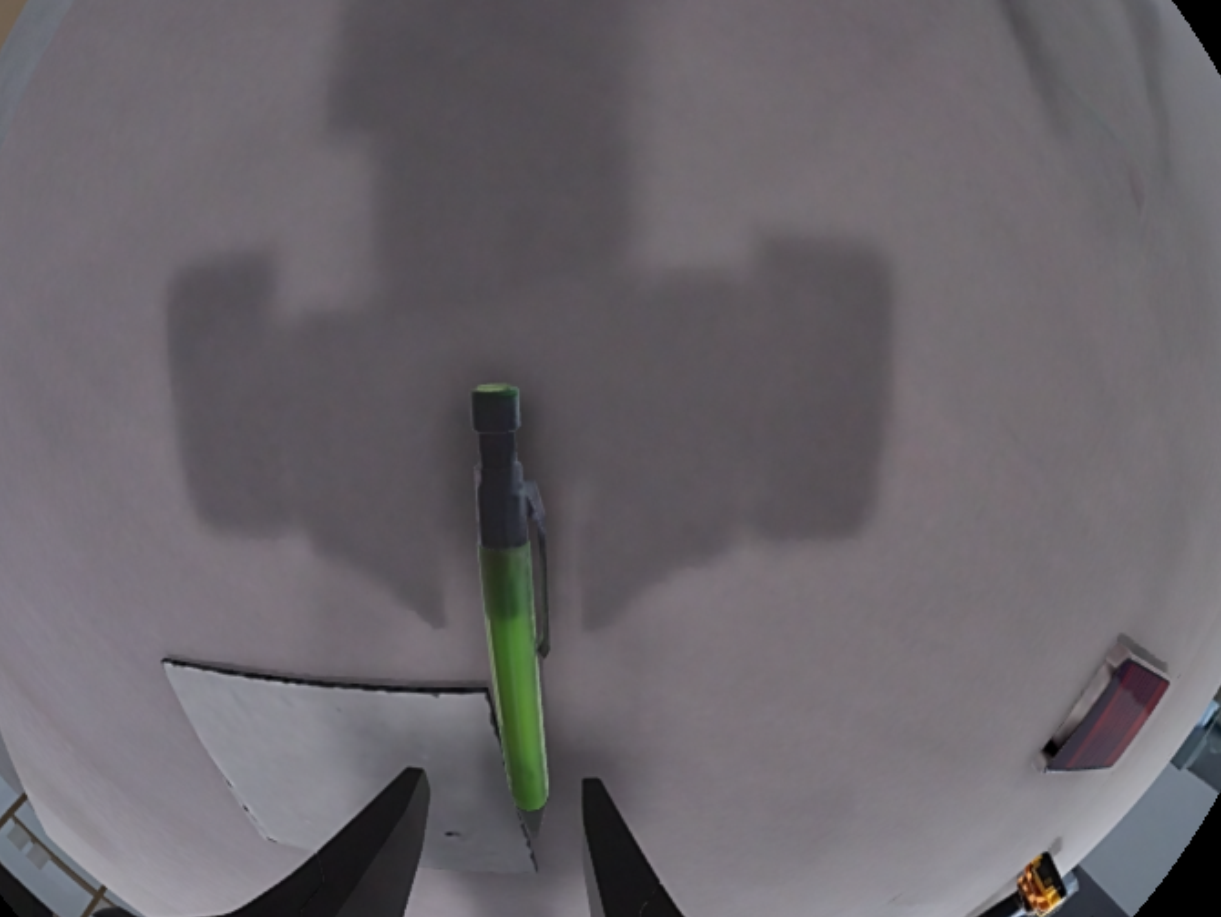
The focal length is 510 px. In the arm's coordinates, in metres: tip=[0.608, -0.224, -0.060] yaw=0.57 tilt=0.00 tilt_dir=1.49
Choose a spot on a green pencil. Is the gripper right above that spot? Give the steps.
Green pencil: at (494, 520)
Spot straight below the gripper: (513, 722)
Gap right in the image ≈ -0.001 m
Gap up in the image ≈ 0.059 m
Image right, in the arm's axes = (cos(yaw), sin(yaw)) = (cos(0.57), sin(0.57)) = (0.842, 0.540)
Image up, in the arm's axes = (-sin(yaw), cos(yaw)) = (-0.540, 0.842)
Move = gap right × image right + gap up × image up = -0.001 × (0.842, 0.540) + 0.059 × (-0.540, 0.842) = (-0.033, 0.049) m
Target = tip + move = (0.608, -0.224) + (-0.033, 0.049) = (0.575, -0.175) m
Distance to move = √((-0.033)² + 0.049²) = 0.059 m
Lined up (within 0.02 m)? 0.059 ≥ 0.02, so no
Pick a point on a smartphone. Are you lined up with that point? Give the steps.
Smartphone: at (1046, 764)
Spot straight below the gripper: (513, 722)
Gap right in the image ≈ 0.272 m
Gap up in the image ≈ -0.104 m
Image right, in the arm's axes = (cos(yaw), sin(yaw)) = (cos(0.57), sin(0.57)) = (0.842, 0.540)
Image up, in the arm's axes = (-sin(yaw), cos(yaw)) = (-0.540, 0.842)
Move = gap right × image right + gap up × image up = 0.272 × (0.842, 0.540) + (-0.104) × (-0.540, 0.842) = (0.285, 0.059) m
Target = tip + move = (0.608, -0.224) + (0.285, 0.059) = (0.893, -0.165) m
Distance to move = √(0.285² + 0.059²) = 0.291 m
Lined up (within 0.02 m)? 0.291 ≥ 0.02, so no
